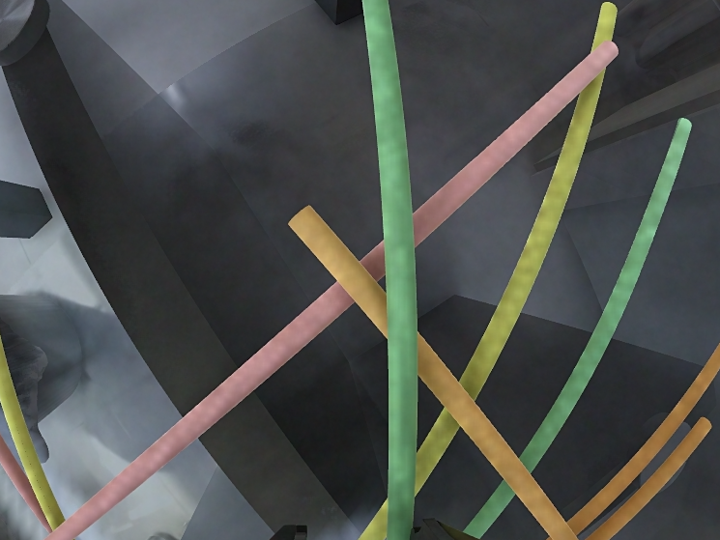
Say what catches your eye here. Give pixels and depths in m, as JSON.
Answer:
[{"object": "yellow straw", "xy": [538, 238], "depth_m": 0.096}, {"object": "pink rod", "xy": [157, 453], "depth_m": 0.081}, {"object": "green rod", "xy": [383, 93], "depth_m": 0.077}]

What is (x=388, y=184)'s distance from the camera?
0.251 feet

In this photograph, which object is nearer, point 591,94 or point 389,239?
point 389,239

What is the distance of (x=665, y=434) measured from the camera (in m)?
0.103

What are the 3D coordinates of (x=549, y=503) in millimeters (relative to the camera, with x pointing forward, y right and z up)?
(87, 52, -60)

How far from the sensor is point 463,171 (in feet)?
0.297

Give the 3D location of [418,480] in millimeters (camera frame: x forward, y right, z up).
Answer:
(91, 16, -52)

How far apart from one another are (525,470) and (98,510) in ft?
0.369

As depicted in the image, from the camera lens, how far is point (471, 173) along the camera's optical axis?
89 mm

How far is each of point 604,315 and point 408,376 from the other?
7.1 cm

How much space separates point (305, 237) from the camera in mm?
80

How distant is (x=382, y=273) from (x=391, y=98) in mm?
37

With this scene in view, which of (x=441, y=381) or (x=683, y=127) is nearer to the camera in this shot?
(x=441, y=381)

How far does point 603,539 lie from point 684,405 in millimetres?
53

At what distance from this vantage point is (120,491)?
80 mm

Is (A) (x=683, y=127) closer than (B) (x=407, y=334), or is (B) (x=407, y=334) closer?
(B) (x=407, y=334)

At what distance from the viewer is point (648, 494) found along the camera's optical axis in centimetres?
9.6

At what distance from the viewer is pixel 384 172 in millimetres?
77
